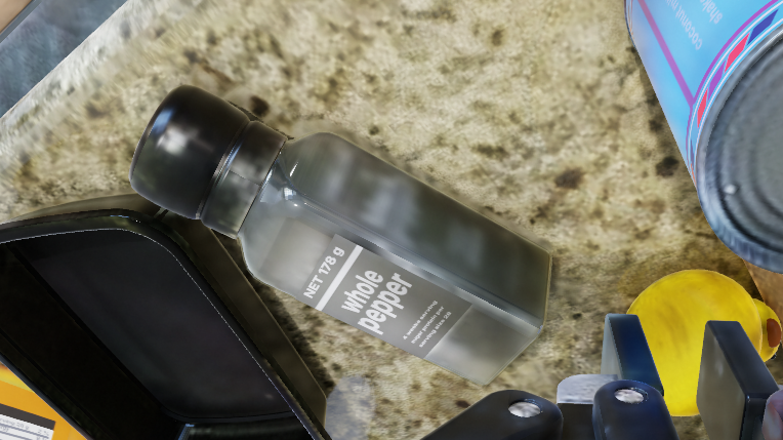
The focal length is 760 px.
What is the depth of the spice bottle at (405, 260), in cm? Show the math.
Actual size ~ 12.7 cm
Edges: (260, 188), (543, 330)
Size in the image = sqrt((543 - 260)**2 + (330 - 188)**2) = 317 px
Distance = focal length * actual size / size in the image = 760 * 12.7 / 317 = 30.4 cm
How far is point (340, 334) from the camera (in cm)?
42.4
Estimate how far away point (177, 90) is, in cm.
29.2
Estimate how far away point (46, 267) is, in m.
0.408
